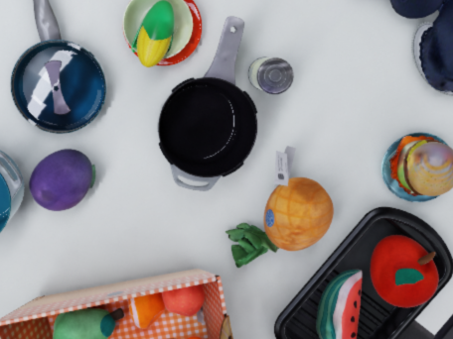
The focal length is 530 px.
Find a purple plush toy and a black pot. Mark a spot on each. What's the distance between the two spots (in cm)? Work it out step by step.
Purple plush toy: at (48, 187), depth ≈ 62.3 cm
Black pot: at (198, 148), depth ≈ 68.2 cm
Difference in the image plane ≈ 18.2 cm
Depth difference = 68.2 - 62.3 = 5.9 cm
Total distance = sqrt(difference in the image plane^2 + depth difference^2) = sqrt(18.2^2 + 5.9^2) = 19.1 cm
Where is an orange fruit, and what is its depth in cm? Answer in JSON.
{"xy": [292, 209], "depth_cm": 62.8}
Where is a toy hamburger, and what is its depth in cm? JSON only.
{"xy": [430, 160], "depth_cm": 64.7}
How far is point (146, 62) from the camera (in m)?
0.607
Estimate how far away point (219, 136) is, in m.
0.683
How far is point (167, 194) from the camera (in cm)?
70.1
